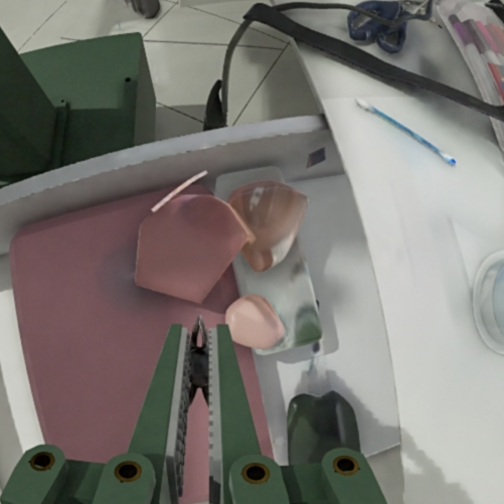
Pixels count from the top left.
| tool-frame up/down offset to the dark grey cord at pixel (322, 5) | Up by 19 centimeters |
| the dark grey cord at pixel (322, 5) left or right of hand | Right |
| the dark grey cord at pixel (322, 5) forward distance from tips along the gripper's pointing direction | 13 centimeters |
